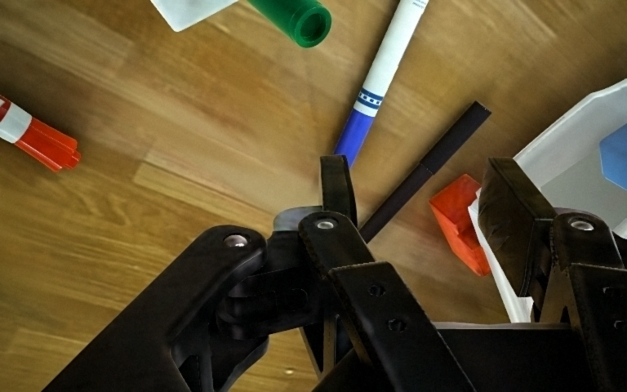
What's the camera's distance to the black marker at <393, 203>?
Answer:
Somewhere near 15.6 inches.
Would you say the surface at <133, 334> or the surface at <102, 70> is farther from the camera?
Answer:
That would be the surface at <102, 70>.
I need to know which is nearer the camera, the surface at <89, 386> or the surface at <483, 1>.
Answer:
The surface at <89, 386>, it seems.
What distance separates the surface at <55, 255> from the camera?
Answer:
The depth is 13.0 inches.
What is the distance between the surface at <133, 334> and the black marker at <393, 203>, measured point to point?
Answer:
roughly 12.3 inches
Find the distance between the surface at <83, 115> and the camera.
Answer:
Its depth is about 11.8 inches.
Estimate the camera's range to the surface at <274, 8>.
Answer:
That's 6.8 inches.
